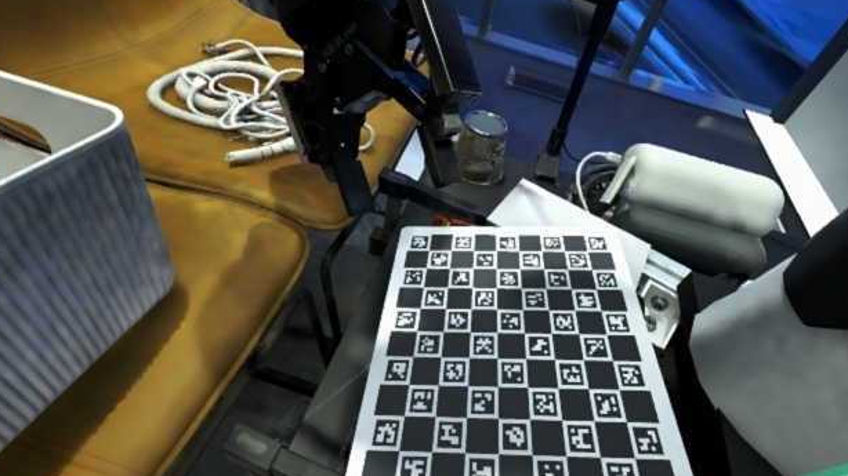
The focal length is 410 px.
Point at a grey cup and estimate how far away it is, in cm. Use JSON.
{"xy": [478, 163], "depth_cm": 49.3}
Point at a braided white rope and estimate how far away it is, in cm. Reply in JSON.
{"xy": [156, 90], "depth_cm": 54.4}
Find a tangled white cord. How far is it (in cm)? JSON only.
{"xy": [243, 97], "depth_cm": 55.0}
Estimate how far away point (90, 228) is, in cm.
25.6
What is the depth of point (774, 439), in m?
0.254
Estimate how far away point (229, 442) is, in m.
0.233
